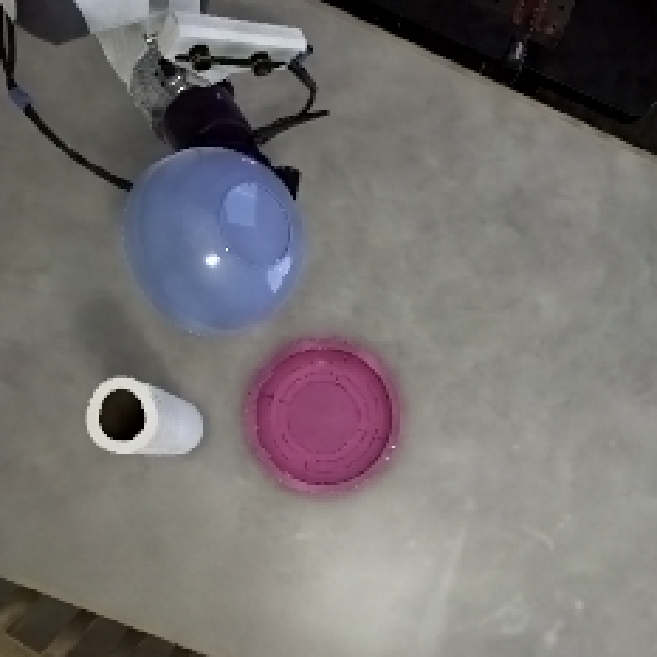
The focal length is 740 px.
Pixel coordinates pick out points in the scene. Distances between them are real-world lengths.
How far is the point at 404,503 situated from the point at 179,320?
1.260 feet

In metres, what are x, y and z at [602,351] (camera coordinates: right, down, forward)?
(0.332, 0.032, 0.898)

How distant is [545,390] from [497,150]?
0.961 feet

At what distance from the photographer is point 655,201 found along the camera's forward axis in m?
0.934

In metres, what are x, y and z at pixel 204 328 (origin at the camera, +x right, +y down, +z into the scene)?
(-0.100, 0.005, 0.616)

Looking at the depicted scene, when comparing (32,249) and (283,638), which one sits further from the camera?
(32,249)

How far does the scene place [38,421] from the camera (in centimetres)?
85.1

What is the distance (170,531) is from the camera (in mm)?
835

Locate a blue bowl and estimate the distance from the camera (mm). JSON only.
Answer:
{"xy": [241, 235], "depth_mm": 582}

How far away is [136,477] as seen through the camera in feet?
2.769

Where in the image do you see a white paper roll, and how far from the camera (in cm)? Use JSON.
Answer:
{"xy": [122, 421], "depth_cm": 66.4}

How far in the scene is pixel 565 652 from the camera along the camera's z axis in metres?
0.830

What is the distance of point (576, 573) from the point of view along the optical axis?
2.780ft

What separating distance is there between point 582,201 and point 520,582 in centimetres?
46.6

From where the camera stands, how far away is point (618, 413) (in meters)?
0.885

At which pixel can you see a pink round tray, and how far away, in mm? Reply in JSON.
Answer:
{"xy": [311, 407], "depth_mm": 866}

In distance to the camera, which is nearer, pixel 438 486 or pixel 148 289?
pixel 148 289

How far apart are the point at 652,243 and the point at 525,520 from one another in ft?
1.220

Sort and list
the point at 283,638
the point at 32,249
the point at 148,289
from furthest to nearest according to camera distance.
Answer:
the point at 32,249
the point at 283,638
the point at 148,289

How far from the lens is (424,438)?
0.868m
